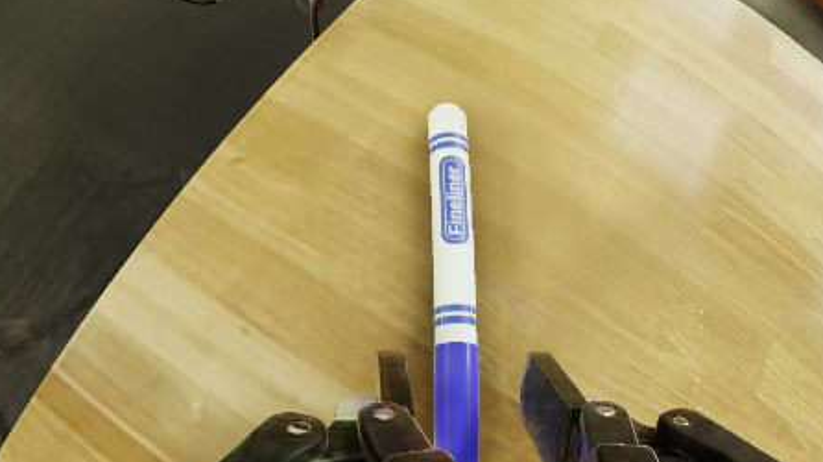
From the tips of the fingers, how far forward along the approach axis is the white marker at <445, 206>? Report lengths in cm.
About 3.8 centimeters.
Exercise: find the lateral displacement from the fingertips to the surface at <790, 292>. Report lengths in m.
It comes to 0.158 meters right.
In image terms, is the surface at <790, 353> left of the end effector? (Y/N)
N
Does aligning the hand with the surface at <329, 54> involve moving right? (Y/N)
N
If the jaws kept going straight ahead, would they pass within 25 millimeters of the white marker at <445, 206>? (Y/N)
N
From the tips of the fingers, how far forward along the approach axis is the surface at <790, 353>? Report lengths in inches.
About 0.9 inches, forward only.
